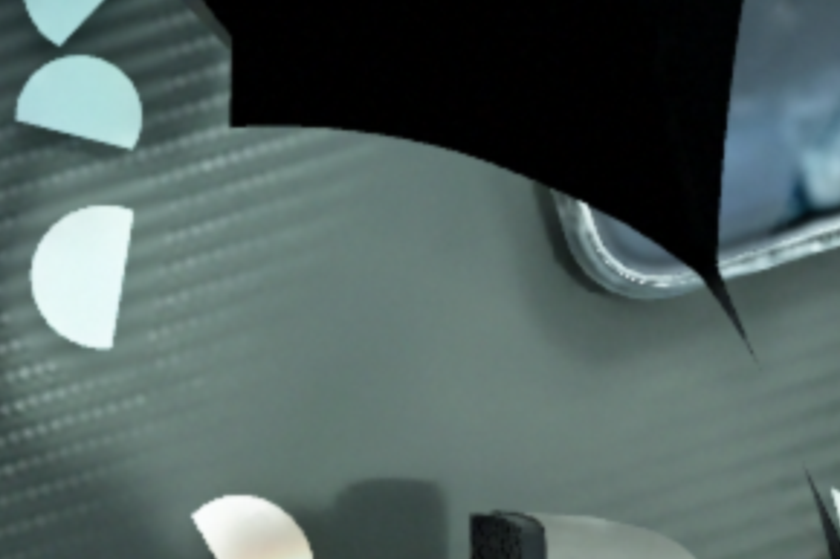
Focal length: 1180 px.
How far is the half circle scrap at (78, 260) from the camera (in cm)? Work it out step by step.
True size ≈ 2.1 cm
Edges: (66, 338), (87, 208)
Size in the image = √((87 - 66)² + (338 - 208)²) = 132 px
Distance from the camera = focal length × true size / size in the image = 1180 × 2.1 / 132 = 18.8 cm
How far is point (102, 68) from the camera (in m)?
0.187
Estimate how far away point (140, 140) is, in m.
0.190
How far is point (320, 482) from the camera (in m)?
0.190
